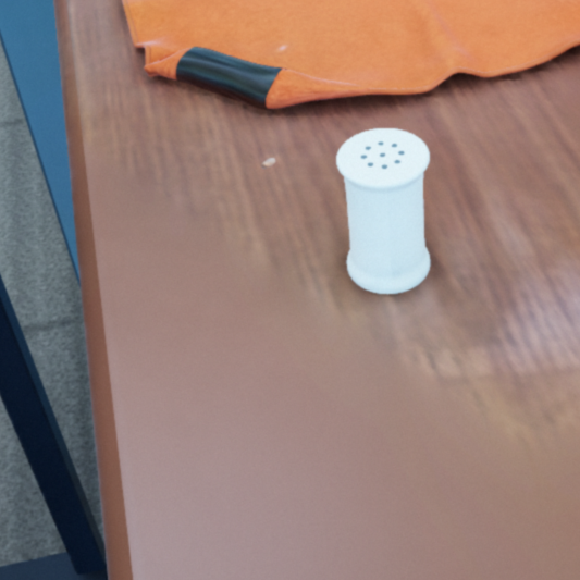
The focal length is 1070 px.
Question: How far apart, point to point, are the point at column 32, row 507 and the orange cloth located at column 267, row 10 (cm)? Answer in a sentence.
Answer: The Euclidean distance from the point at column 32, row 507 to the orange cloth located at column 267, row 10 measures 88.2 cm.

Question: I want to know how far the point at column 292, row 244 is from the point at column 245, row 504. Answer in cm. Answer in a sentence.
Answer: Going straight from the point at column 292, row 244 to the point at column 245, row 504 covers 10.9 cm.

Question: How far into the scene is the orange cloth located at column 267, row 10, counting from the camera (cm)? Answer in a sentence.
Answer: The orange cloth located at column 267, row 10 appears at a camera distance of 49.8 cm.

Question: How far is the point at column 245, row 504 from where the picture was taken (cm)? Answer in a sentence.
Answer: In this image, the depth of the point at column 245, row 504 is roughly 31.4 cm.

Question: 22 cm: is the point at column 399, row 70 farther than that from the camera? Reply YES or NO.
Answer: YES

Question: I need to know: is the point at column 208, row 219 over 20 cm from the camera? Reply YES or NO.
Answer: YES

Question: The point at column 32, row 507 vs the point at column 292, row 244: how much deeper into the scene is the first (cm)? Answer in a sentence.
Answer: The extra depth of the point at column 32, row 507 over the point at column 292, row 244 is 85.1 cm.

